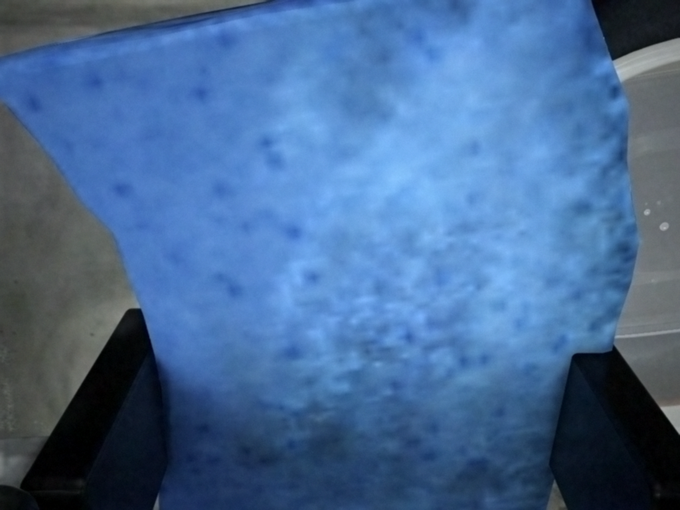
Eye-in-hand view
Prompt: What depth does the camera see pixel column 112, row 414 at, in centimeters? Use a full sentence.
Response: The range from the camera to pixel column 112, row 414 is 6.9 cm.

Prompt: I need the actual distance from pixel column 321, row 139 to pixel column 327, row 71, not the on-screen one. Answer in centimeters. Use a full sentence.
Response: In the real scene, pixel column 321, row 139 and pixel column 327, row 71 are separated by 0.8 cm, point to point.

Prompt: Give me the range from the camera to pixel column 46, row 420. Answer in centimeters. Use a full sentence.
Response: Measured from the camera, pixel column 46, row 420 is 33.4 cm away.

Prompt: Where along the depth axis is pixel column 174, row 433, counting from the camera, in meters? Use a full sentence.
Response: Pixel column 174, row 433 sits 0.087 m from the camera.

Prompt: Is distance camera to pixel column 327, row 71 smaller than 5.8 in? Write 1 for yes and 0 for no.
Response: 1

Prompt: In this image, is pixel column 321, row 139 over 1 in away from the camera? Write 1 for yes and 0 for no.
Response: 1

